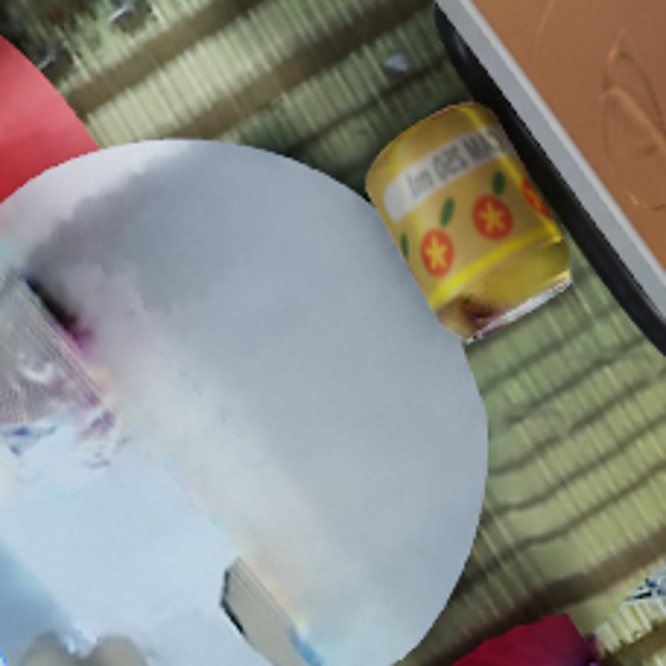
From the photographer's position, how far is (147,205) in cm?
46.8

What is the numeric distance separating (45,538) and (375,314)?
18.2 centimetres

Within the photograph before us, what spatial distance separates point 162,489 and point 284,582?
2.86 inches

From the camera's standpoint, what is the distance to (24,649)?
44.3 cm

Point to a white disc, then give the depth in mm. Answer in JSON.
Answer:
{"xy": [109, 606], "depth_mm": 457}

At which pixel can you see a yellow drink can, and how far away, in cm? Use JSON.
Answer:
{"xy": [480, 238], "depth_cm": 45.6}

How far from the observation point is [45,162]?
1.591ft

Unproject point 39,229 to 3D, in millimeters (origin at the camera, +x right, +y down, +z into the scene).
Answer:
(-128, -44, 461)

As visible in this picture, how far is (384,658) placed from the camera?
485mm

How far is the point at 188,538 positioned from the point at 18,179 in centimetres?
18.0

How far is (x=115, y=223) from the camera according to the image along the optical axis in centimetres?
46.3

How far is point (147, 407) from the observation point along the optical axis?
18.53 inches

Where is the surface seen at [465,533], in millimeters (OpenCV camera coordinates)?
(63, 96, 496)

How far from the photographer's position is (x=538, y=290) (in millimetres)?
457

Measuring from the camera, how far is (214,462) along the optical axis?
0.474 metres
